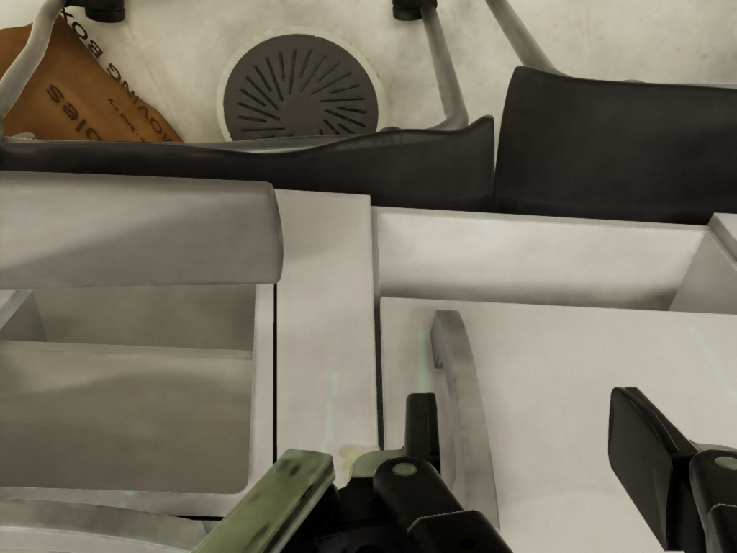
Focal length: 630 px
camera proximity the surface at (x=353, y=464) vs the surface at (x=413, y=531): the surface at (x=413, y=531)
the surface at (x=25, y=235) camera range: 285 mm
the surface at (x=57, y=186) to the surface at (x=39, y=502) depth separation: 62 mm
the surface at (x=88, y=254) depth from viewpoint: 291 mm
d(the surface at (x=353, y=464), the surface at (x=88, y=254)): 208 mm
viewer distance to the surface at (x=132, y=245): 288 mm
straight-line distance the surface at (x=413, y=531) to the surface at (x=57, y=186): 238 mm
